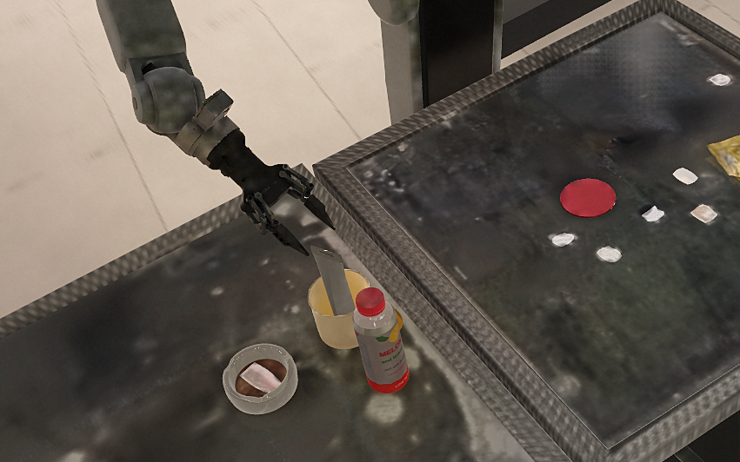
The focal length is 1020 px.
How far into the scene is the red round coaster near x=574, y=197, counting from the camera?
~1.67m
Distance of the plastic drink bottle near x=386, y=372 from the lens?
~1.40m
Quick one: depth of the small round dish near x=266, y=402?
~1.44m
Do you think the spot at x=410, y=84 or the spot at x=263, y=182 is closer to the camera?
the spot at x=263, y=182
